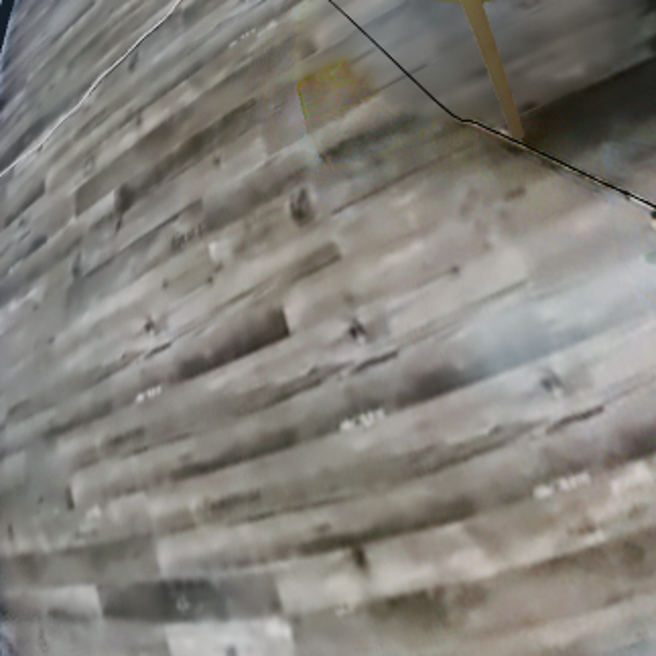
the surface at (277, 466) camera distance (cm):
103.1
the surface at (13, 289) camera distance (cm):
166.4
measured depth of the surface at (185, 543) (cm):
111.3
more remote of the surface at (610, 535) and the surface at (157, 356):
surface at (157, 356)
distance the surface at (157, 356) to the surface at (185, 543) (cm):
41.7
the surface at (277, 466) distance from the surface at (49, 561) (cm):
84.6
